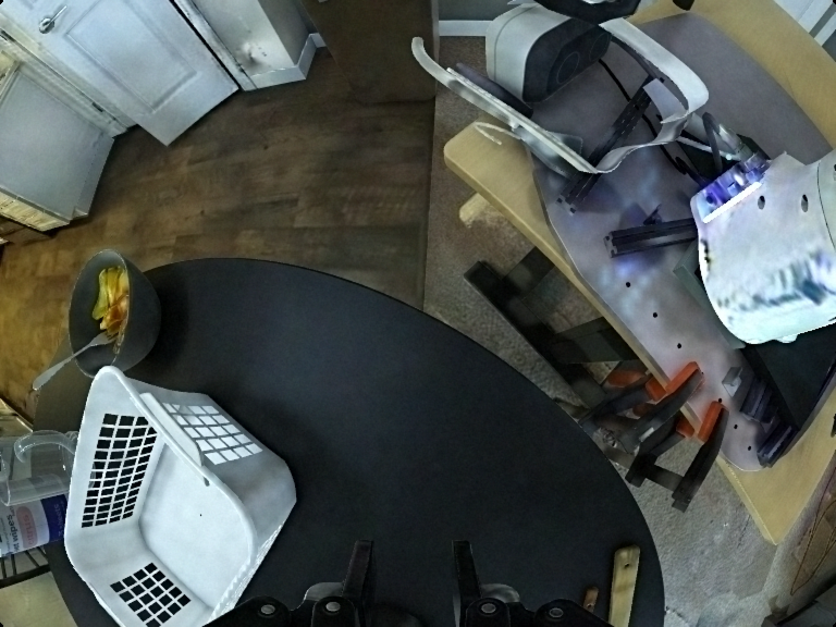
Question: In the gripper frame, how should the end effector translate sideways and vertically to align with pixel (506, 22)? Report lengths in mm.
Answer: right 83 millimetres and up 370 millimetres

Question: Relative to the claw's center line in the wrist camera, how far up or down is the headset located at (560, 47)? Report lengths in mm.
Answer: up 344 millimetres

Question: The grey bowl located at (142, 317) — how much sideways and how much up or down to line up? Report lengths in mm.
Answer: left 270 millimetres and up 102 millimetres

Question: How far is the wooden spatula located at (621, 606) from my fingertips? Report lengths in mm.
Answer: approx. 291 millimetres

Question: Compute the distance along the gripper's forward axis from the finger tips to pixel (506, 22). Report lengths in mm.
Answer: approx. 108 millimetres

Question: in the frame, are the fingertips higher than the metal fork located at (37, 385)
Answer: no

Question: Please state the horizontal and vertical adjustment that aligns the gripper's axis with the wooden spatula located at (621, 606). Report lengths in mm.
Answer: right 199 millimetres and down 181 millimetres

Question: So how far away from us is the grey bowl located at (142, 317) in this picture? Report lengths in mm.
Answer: approx. 280 millimetres

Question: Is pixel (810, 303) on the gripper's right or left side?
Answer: right

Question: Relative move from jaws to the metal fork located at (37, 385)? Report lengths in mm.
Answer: left 406 millimetres, up 25 millimetres and forward 101 millimetres

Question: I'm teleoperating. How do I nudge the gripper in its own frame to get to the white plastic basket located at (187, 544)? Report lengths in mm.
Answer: left 260 millimetres, down 157 millimetres and forward 176 millimetres

